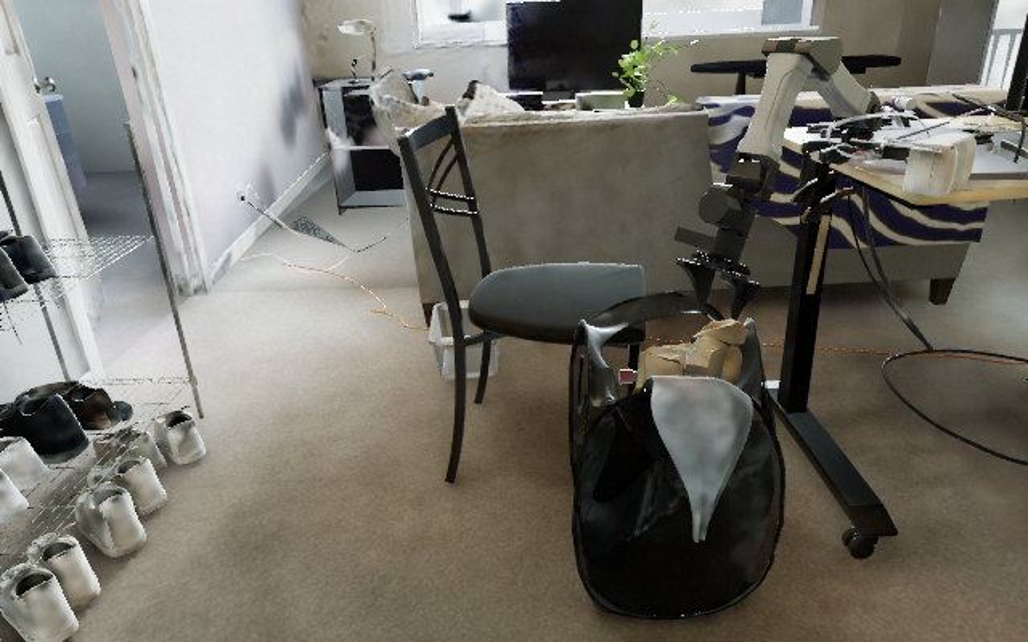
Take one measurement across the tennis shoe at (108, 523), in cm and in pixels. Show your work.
True size ≈ 17.2 cm
Edge pixels: (94, 488), (121, 555)
Size in the image = √((121 - 94)² + (555 - 488)²) = 72 px
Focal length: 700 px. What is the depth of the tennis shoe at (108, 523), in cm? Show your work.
Depth = focal length × true size / size in the image = 700 × 17.2 / 72 = 167.2 cm
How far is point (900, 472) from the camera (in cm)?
181.2
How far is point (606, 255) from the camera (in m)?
2.573
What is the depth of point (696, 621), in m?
1.416
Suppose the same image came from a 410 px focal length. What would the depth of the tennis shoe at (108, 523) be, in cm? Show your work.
Depth = focal length × true size / size in the image = 410 × 17.2 / 72 = 97.9 cm
